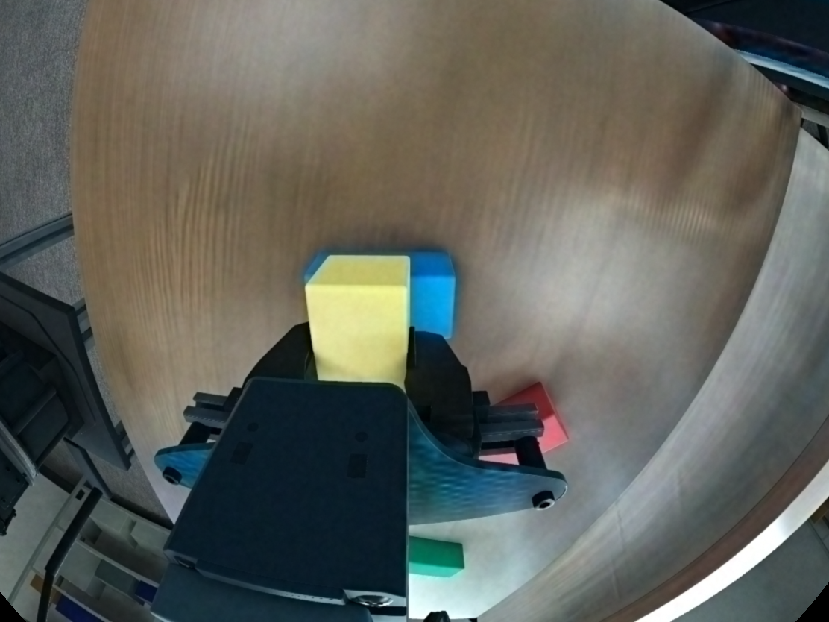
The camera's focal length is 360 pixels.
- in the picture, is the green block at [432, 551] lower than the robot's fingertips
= yes
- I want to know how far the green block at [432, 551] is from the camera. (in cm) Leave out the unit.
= 25.8
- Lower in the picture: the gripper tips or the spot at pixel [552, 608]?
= the spot at pixel [552, 608]
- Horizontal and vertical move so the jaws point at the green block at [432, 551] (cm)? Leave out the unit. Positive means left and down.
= [-3.5, 26.2]
